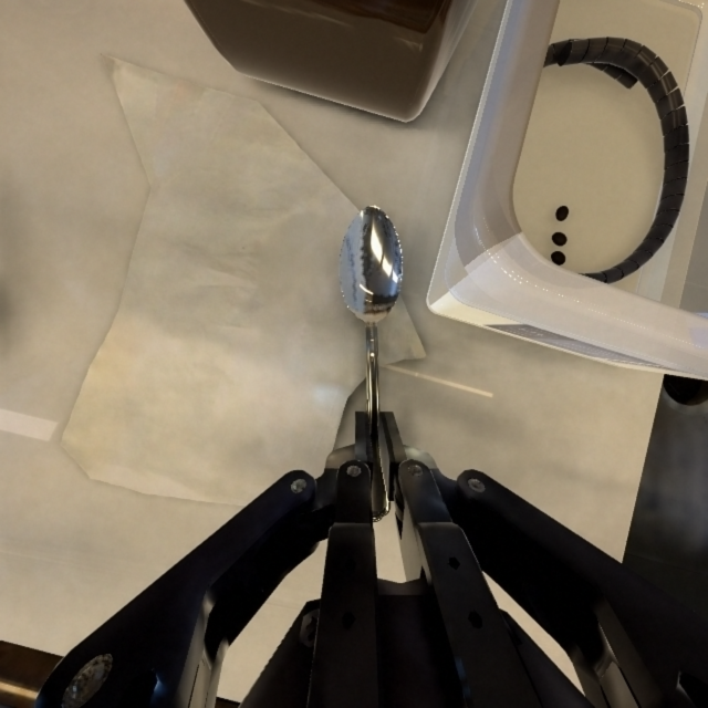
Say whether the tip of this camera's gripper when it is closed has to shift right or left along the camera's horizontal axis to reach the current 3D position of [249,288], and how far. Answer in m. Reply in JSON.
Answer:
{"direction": "left", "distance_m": 0.085}

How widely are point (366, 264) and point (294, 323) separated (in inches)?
2.50

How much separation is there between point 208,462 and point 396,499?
136mm

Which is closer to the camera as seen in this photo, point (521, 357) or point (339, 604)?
point (339, 604)

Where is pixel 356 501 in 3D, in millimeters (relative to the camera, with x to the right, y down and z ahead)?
(1, 45, 70)

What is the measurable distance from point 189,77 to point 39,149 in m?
0.12

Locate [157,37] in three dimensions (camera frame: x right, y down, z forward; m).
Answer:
(-0.145, -0.234, 0.167)

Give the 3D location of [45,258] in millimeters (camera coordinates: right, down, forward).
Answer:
(-218, -68, 160)

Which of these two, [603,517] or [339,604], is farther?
[603,517]

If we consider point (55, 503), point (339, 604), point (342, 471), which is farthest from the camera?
point (55, 503)

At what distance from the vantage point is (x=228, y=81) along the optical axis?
167mm

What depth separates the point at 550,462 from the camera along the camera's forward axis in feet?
0.53

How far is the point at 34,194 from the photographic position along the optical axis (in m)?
0.16

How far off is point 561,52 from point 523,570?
0.968 feet

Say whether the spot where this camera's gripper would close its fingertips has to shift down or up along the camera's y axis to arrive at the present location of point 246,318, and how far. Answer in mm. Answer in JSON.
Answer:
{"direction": "up", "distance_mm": 65}

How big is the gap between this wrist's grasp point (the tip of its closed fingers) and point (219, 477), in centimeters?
11.5

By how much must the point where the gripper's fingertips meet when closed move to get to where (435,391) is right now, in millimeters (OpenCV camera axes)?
(47, -13, 35)

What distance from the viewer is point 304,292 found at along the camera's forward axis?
160 millimetres

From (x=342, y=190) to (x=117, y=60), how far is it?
183mm

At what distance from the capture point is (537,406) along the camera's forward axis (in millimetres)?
163

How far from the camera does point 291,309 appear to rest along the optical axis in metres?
0.16

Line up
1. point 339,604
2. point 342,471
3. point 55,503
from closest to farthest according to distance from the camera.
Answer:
point 339,604 < point 342,471 < point 55,503

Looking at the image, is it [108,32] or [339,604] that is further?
[108,32]

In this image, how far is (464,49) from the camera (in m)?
0.17

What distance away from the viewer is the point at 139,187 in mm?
163

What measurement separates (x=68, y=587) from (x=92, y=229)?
0.25m

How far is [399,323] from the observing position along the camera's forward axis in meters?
0.16
